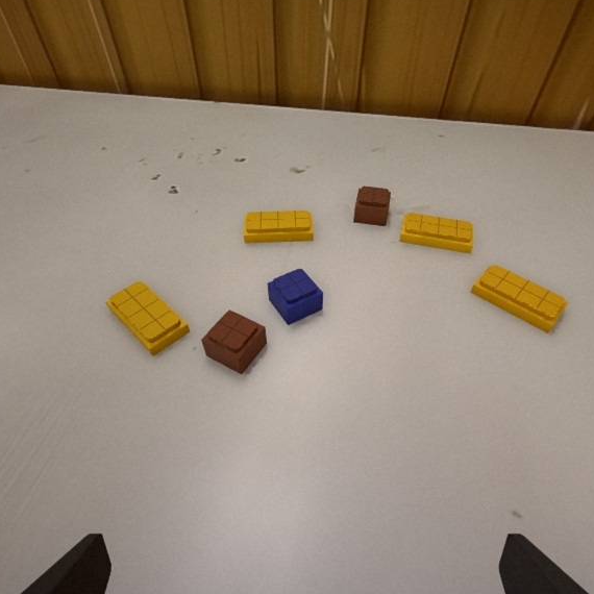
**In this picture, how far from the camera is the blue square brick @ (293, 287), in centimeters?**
Its depth is about 30.3 centimeters.

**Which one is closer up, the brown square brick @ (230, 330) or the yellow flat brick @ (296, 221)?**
I'd say the brown square brick.

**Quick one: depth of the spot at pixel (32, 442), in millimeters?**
The camera is 249 millimeters from the spot at pixel (32, 442).

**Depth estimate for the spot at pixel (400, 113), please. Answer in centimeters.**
Looks like 56.3 centimeters.

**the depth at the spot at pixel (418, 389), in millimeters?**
270 millimeters from the camera.

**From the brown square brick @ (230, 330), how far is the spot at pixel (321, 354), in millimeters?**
That's roughly 67 millimeters.

